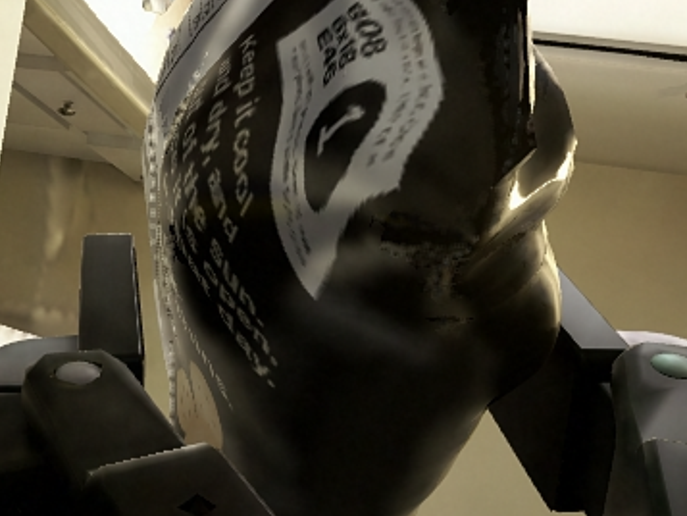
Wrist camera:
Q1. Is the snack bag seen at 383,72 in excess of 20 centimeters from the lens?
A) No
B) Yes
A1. A

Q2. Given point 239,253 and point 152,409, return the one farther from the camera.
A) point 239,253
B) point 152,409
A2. A

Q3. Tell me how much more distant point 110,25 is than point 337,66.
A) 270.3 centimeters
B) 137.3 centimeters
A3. B

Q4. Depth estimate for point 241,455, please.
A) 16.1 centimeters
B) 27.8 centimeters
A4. A

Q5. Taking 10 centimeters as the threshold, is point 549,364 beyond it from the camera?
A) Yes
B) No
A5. A

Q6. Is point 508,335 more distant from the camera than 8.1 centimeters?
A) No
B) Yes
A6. B

